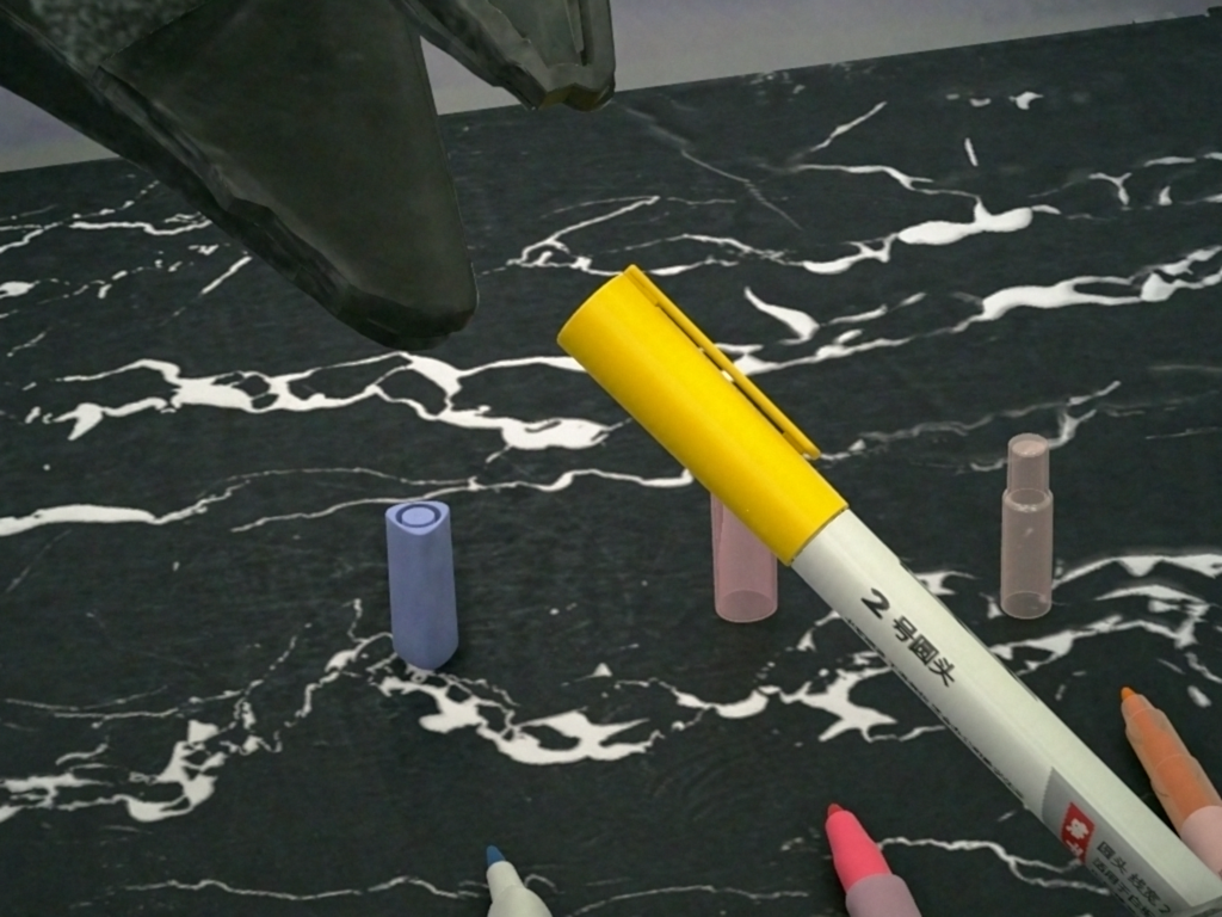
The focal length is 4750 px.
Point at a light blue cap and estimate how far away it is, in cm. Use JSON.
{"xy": [409, 601], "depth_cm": 88.1}
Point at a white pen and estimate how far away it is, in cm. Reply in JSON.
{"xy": [945, 662], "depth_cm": 57.7}
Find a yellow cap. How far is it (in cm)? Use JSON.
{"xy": [660, 362], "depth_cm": 58.4}
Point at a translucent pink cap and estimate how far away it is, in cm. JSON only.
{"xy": [1026, 488], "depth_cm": 88.1}
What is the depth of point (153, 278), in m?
1.019
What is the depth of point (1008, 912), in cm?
81.8
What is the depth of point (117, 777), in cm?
86.1
